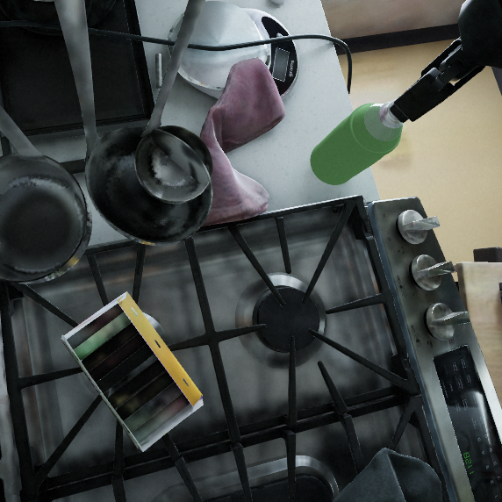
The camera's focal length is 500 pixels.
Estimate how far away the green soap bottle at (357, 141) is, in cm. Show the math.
True size ~ 6.8 cm
Edges: (343, 120), (373, 163)
Size in the image = sqrt((373 - 343)**2 + (163 - 120)**2) = 52 px
Depth = focal length * true size / size in the image = 500 * 6.8 / 52 = 65.4 cm
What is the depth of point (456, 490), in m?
0.652
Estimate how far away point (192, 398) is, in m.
0.506
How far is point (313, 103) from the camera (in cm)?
78.8
